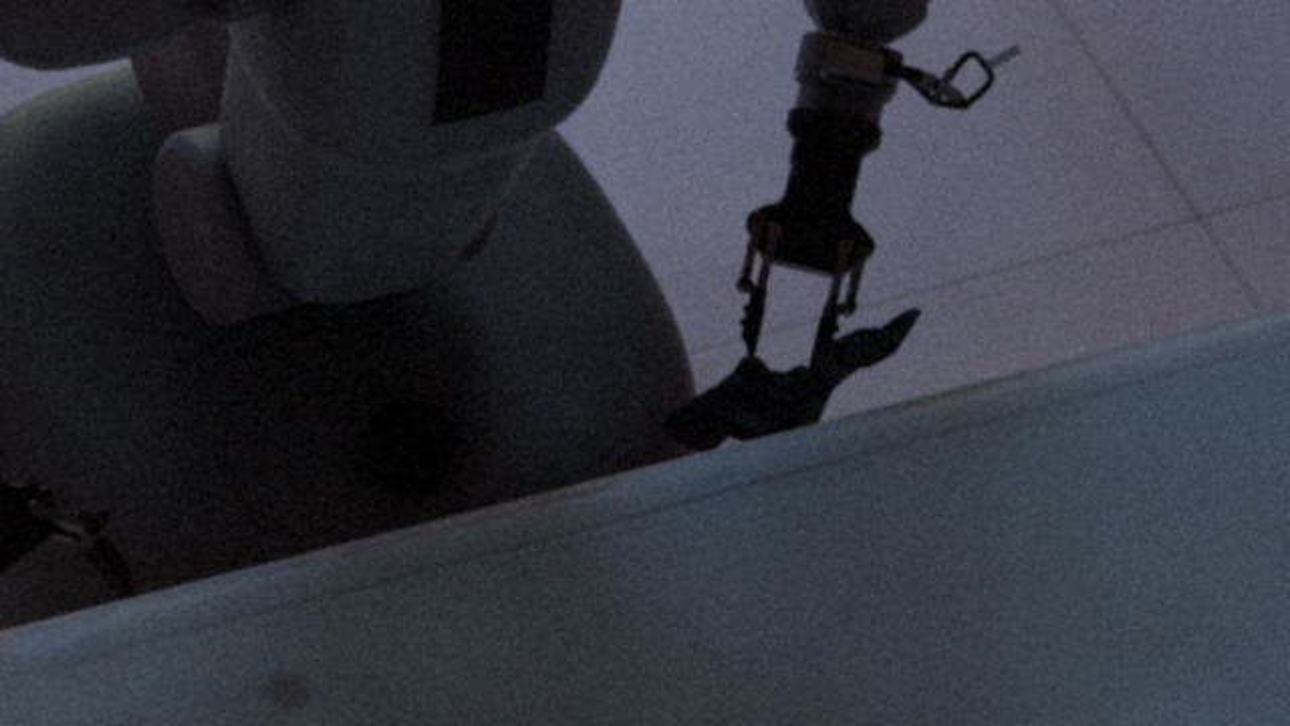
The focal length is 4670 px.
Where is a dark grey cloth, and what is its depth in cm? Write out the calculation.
Location: (708, 418)
Opposite edges: (663, 424), (882, 360)
Size in the image = √((882 − 663)² + (424 − 360)²) = 228 px
True size ≈ 16.6 cm
Distance from the camera = focal length × true size / size in the image = 4670 × 16.6 / 228 = 340.0 cm
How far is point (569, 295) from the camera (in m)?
3.42
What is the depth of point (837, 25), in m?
3.34
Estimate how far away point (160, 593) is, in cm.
296.8
